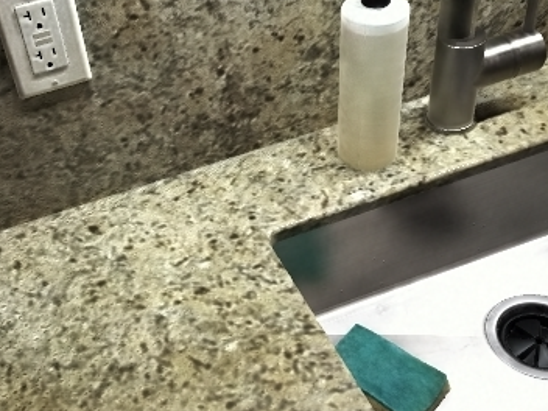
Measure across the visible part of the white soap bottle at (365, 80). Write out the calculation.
Actual size ≈ 6.0 cm
Edge pixels: (339, 79), (403, 83)
Size in pixels = √((403 − 339)² + (83 − 79)²) = 64 px
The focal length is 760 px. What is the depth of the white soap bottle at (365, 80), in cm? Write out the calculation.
Depth = focal length × actual size ÷ size in pixels = 760 × 6.0 ÷ 64 = 71.2 cm
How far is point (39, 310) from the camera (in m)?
0.709
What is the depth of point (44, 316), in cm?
70.2
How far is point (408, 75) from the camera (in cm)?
84.7
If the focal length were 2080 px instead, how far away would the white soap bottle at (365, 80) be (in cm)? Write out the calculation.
Depth = focal length × actual size ÷ size in pixels = 2080 × 6.0 ÷ 64 = 195.0 cm
